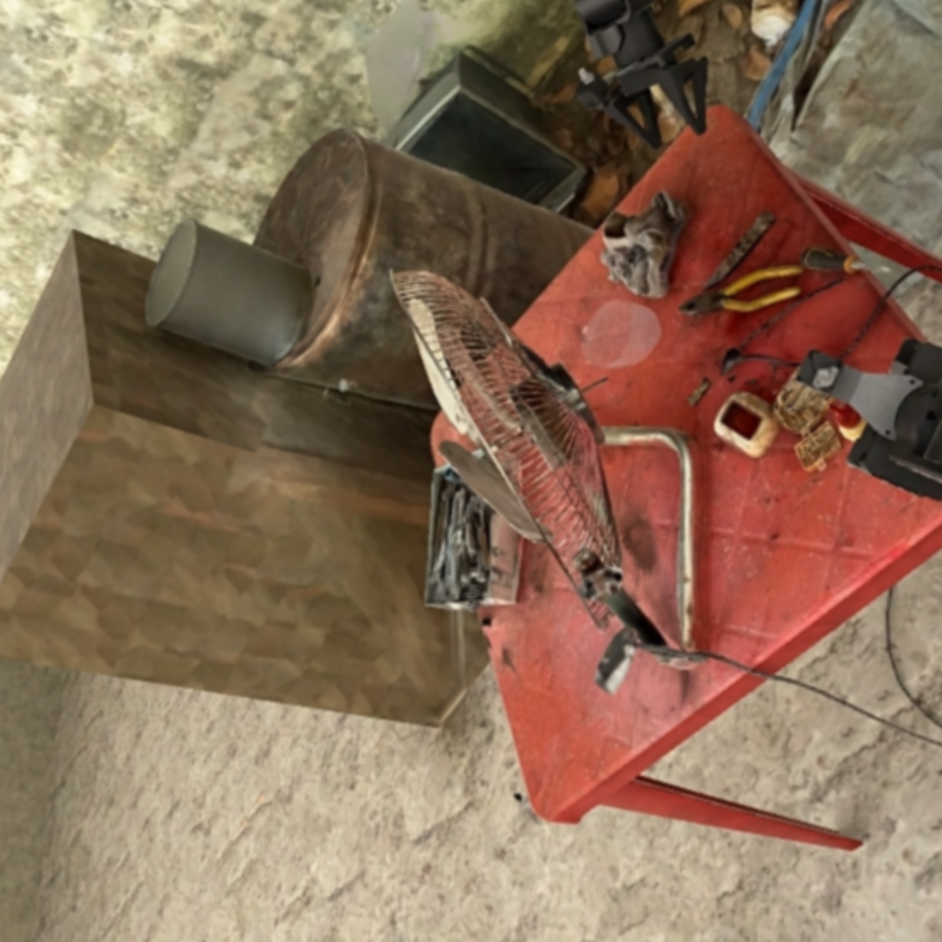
Q: Confirm or deny: the clear tapered container @ x=603, y=345 is wider than 0.16 feet. Reply YES or NO.
A: YES
